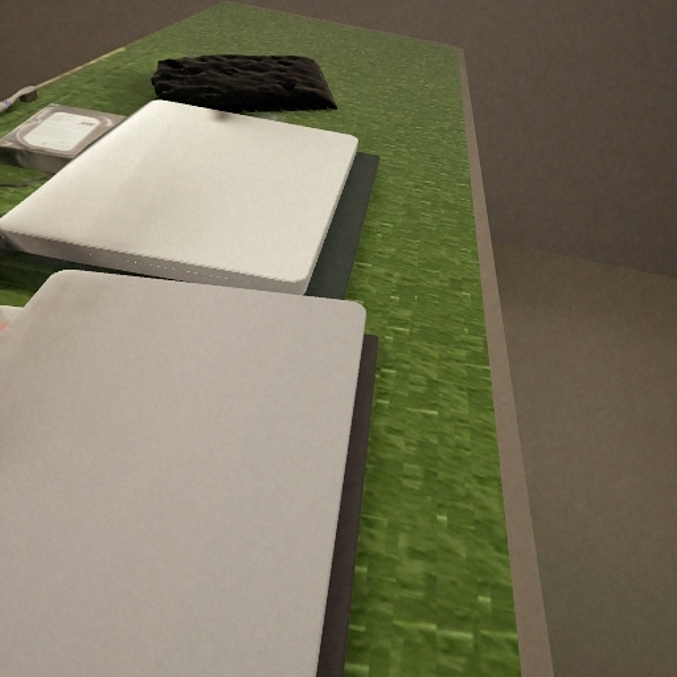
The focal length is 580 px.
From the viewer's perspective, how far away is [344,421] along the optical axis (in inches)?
13.10

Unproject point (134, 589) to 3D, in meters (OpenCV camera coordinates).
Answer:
(-0.084, 0.103, 0.240)

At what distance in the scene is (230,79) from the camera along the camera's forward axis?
86.3 cm

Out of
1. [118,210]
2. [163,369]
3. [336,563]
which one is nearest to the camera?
[336,563]

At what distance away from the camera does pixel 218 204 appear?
516 mm

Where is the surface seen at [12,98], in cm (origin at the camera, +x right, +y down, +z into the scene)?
(-40.1, -29.5, 71.3)

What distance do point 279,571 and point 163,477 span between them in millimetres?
75

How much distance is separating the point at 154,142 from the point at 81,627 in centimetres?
50.1

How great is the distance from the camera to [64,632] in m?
0.223

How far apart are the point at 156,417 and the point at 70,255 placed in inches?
7.69

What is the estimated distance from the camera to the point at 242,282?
17.39 inches

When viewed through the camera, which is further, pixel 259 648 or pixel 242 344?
pixel 242 344

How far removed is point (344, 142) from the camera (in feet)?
2.259

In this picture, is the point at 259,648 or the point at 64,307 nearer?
the point at 259,648

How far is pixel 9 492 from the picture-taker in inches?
10.45

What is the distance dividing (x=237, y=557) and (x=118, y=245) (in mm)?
275

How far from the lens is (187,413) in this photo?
31.9cm
